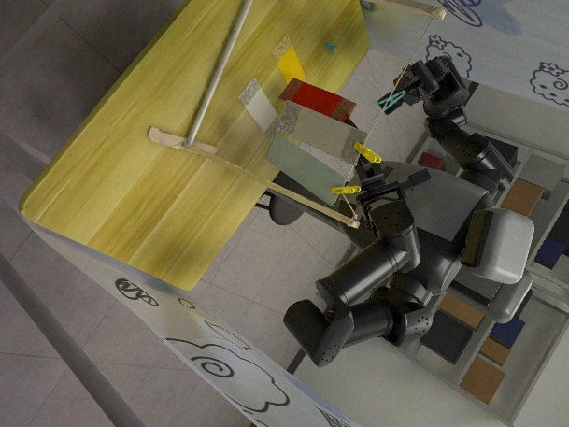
Camera-to-yellow rectangular strip at pixel (291,64) range? Reply in plain English.
=> 120.6 cm, roughly.
Which is at a greater distance from the camera, the grey-green rectangular strip at pixel (299,164) or the point at (9,270)? Reply in plain English.
=> The grey-green rectangular strip at pixel (299,164) is the more distant one.
Looking at this photo, what's the depth of the white rectangular strip at pixel (271,120)? Reply in plain English.
=> It's about 124.9 cm away.
depth of the wooden drying stand at pixel (159,137)
Reply in plain English.
=> Approximately 96.9 cm.
Hey, which is nearer the camera, the point at (483,306) or the point at (61,139)? Reply in plain English.
=> Pretty sure it's the point at (483,306).
